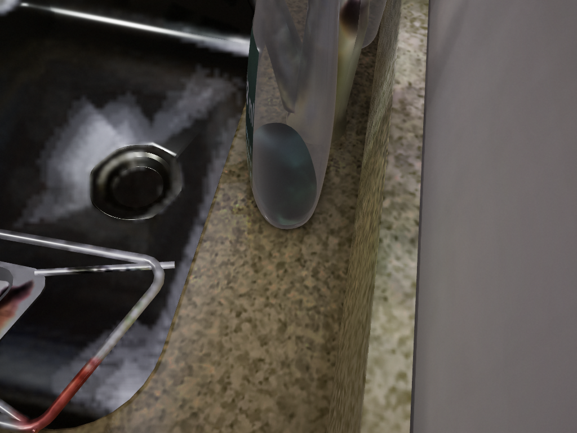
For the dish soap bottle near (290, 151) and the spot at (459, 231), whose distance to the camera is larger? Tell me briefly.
The dish soap bottle near (290, 151) is further away.
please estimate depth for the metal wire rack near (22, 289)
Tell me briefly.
It's roughly 282 mm from the lens.
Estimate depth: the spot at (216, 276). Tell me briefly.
Depth: 304 mm.
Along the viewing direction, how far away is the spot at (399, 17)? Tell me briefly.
That's 315 mm.
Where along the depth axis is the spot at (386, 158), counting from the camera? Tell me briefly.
247 mm from the camera.
